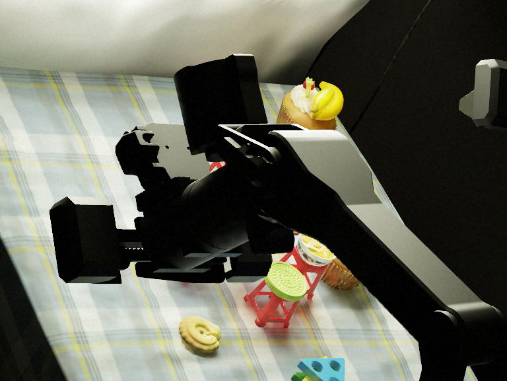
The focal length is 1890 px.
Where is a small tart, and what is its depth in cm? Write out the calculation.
Position in the image: (193, 329)
Opposite edges: (179, 324), (219, 343)
Size in the image = √((219 - 179)² + (343 - 324)²) = 44 px
Actual size ≈ 4.1 cm
Depth = focal length × actual size / size in the image = 1890 × 4.1 / 44 = 176.1 cm
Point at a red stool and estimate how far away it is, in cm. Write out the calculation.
Position in the image: (260, 320)
Opposite edges: (245, 294), (290, 319)
Size in the image = √((290 - 245)² + (319 - 294)²) = 51 px
Actual size ≈ 4.9 cm
Depth = focal length × actual size / size in the image = 1890 × 4.9 / 51 = 181.6 cm
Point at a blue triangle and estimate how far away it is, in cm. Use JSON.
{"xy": [306, 364], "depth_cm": 173.9}
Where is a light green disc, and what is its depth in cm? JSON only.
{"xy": [294, 283], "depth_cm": 177.6}
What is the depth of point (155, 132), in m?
1.43
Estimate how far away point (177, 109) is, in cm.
196.5
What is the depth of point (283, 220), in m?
1.29
